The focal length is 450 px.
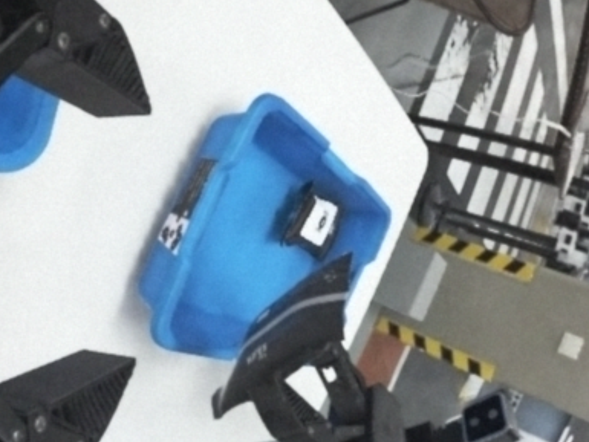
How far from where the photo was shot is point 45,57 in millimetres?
107

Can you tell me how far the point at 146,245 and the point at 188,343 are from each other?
10.2 cm

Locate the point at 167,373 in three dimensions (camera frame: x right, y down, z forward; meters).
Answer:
(-0.144, 0.171, 0.474)

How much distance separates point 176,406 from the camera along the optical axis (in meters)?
0.50

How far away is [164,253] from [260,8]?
0.26 meters

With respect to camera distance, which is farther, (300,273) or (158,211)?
(300,273)

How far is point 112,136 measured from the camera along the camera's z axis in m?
0.35

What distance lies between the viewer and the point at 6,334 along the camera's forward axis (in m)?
0.31

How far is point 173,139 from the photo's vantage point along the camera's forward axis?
1.313ft

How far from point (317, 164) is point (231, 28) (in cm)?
17.4

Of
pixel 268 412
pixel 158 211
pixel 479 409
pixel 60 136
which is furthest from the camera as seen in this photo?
pixel 158 211

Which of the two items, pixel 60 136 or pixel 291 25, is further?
pixel 291 25

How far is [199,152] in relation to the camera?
0.41m

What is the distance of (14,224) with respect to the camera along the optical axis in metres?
0.30

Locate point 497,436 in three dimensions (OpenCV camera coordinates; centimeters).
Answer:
(16.5, 17.3, 31.0)

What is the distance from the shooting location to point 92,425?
0.13 m

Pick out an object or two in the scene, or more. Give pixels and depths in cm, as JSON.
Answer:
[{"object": "black packet", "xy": [308, 312], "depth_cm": 27.4}]

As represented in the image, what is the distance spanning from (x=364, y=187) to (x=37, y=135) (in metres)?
0.38
